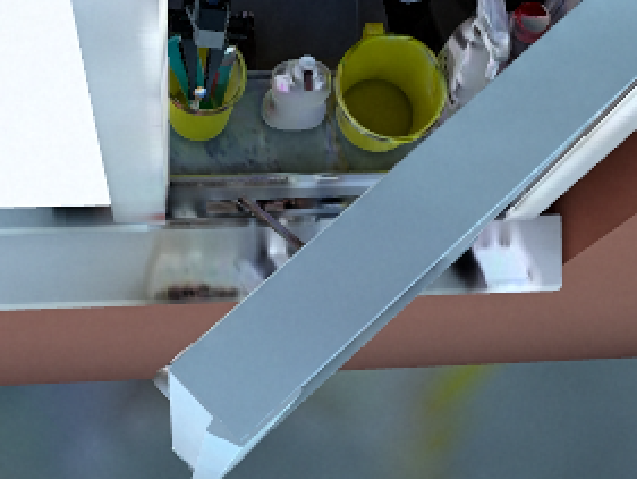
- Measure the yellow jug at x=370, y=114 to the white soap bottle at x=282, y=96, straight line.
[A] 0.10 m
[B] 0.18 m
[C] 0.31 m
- [B]
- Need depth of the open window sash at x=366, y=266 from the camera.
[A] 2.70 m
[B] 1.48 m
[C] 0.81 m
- [C]
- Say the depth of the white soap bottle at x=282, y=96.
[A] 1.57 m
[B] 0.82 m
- [A]
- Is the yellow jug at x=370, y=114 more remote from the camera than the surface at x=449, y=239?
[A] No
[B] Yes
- [B]
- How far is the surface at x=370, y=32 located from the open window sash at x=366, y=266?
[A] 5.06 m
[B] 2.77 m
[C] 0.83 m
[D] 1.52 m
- [C]
